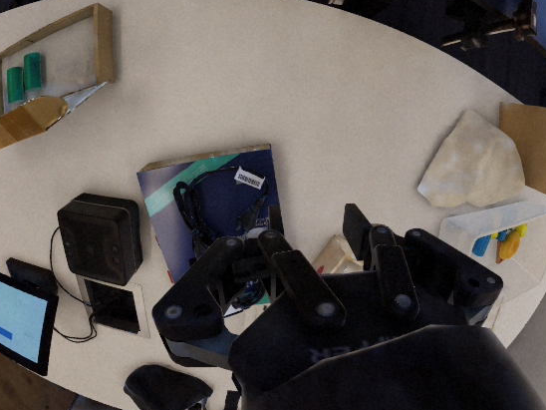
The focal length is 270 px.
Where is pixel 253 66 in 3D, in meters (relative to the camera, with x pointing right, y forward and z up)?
(-0.026, 0.323, 0.186)

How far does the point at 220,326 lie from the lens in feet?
0.259

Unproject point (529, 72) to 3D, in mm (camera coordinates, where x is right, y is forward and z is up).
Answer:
(1651, 974, 820)

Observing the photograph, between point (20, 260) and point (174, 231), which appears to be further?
point (20, 260)

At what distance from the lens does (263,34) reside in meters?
0.307

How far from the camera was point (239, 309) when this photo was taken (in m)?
0.374

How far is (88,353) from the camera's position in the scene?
0.529 m

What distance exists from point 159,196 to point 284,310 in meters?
0.297

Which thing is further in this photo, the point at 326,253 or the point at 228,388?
the point at 228,388

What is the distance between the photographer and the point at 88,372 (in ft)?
1.865

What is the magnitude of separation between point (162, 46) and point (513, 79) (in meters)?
1.822

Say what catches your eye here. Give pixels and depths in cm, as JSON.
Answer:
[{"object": "black cable", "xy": [246, 175], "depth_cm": 29.5}, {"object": "cream irregular slab", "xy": [493, 157], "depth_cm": 32.9}, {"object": "tablet screen", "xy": [31, 295], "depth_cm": 37.0}, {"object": "cardboard box", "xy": [85, 40], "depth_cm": 27.1}, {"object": "wooden shape sorter cube", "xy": [523, 124], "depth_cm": 30.0}]

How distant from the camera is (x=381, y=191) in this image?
398mm

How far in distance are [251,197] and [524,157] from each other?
474mm

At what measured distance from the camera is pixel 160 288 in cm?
44.5

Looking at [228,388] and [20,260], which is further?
[228,388]

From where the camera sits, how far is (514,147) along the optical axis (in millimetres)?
306

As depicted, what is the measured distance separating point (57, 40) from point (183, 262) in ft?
1.362
